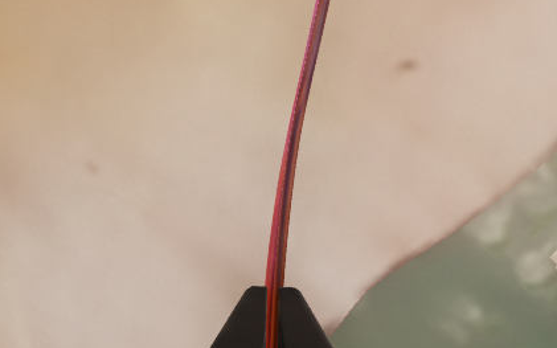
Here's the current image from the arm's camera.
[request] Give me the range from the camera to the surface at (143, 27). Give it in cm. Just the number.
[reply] 14.7
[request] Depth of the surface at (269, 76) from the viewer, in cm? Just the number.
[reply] 14.9
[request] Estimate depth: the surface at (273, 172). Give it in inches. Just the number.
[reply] 6.0
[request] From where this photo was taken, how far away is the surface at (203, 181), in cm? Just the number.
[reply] 15.2
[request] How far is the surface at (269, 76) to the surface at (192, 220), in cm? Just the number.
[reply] 3.5
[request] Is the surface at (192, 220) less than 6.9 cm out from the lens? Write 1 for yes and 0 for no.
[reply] 0
